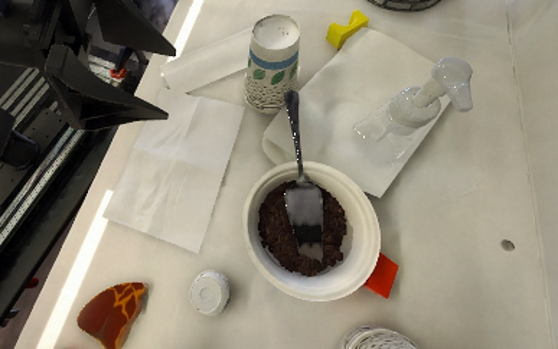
The small white pod cup at (211, 292) lies at roughly 0.326 meters from the camera.
The yellow arch block at (359, 19) lies at roughly 0.477 meters from the camera.
The white napkin at (192, 173) lies at roughly 0.398 meters from the camera.
The white bowl at (349, 270) lies at roughly 0.358 meters from the camera.
